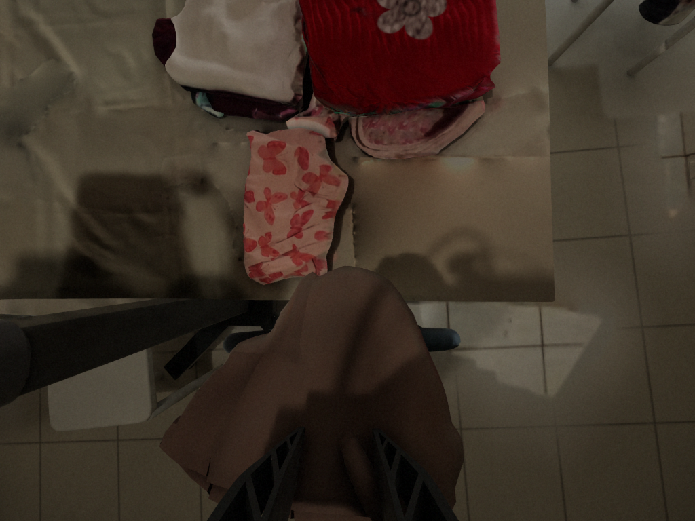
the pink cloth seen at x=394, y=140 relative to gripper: 9.1 centimeters right; 28.9 centimeters up; 31.5 centimeters forward
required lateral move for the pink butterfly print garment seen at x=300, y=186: left
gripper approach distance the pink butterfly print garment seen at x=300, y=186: 28.8 centimeters
